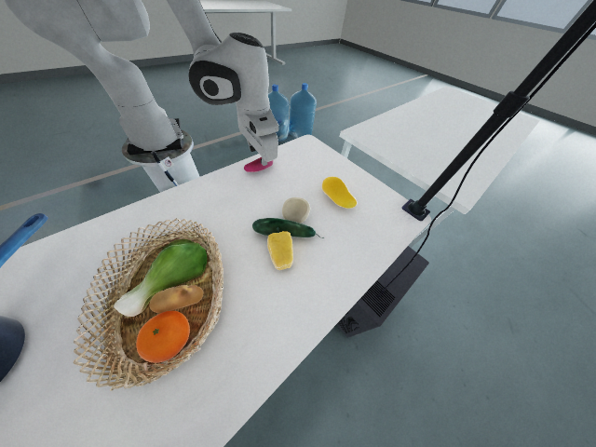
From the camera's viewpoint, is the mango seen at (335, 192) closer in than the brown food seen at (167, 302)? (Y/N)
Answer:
N
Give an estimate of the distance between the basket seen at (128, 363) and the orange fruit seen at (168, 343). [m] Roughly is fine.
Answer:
~0.09m
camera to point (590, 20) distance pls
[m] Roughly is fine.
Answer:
~0.28m
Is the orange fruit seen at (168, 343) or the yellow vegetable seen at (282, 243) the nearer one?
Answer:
The orange fruit
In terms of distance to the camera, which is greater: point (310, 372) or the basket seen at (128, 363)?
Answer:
Point (310, 372)
